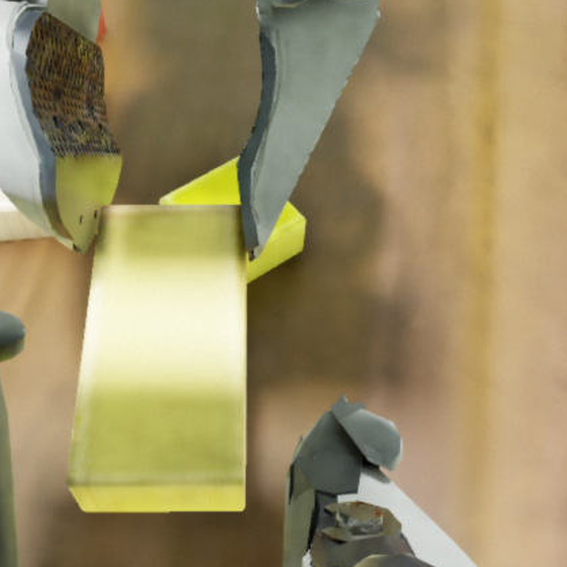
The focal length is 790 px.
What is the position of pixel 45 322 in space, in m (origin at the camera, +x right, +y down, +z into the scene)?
(-0.066, 0.011, 0.215)

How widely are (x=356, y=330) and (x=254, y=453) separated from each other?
0.05 metres

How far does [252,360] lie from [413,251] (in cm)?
5.9

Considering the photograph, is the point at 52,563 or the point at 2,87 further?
the point at 52,563

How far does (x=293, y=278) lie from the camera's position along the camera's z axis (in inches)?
8.91

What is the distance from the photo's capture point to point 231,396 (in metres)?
0.14

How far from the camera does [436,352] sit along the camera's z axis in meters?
0.21

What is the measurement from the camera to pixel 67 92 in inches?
5.60

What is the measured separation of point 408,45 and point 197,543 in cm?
18.8

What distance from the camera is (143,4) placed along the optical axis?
29.1 cm

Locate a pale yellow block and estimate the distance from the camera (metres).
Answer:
(148, 327), 0.144 metres

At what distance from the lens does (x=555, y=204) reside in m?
0.25

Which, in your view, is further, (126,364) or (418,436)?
(418,436)

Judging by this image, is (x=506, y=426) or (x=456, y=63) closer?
(x=506, y=426)

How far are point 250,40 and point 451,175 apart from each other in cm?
8.8

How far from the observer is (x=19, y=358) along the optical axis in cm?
20.8

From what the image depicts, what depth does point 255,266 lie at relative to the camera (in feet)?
0.72

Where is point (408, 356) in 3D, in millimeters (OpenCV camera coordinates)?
(34, 20, 214)
